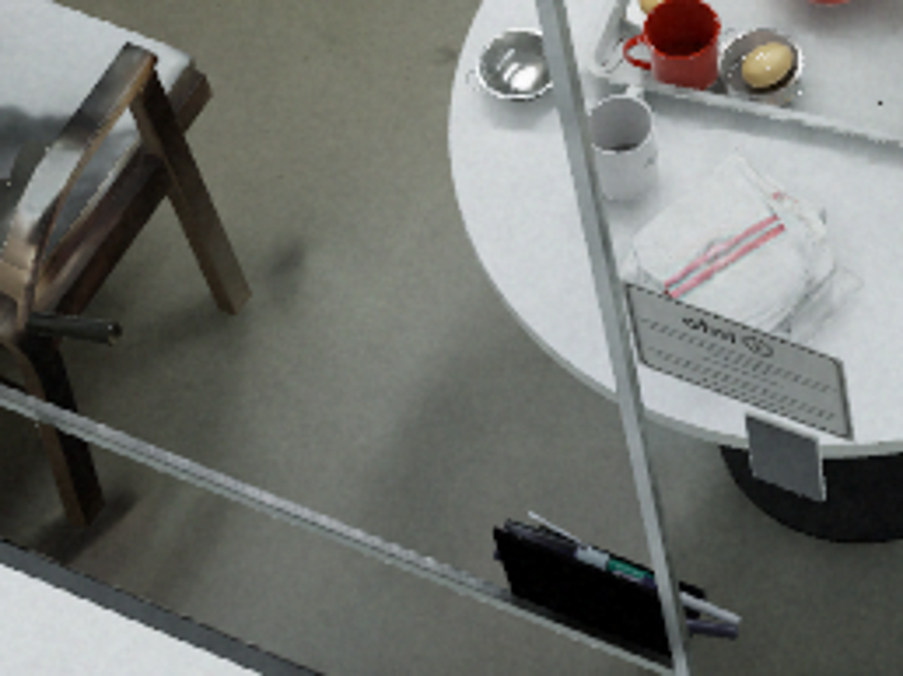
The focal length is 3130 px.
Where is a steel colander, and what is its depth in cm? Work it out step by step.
Location: (516, 61)
Edges: (509, 31), (509, 98)
Apparent size = 98 - 31 = 67 px
Actual size: about 7.9 cm
Distance = focal length * actual size / apparent size = 3130 * 7.9 / 67 = 369.1 cm
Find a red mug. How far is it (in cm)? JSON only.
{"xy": [677, 57], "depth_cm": 357.6}
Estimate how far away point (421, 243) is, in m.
4.415
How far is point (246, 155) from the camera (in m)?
4.527
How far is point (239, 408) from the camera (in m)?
4.275
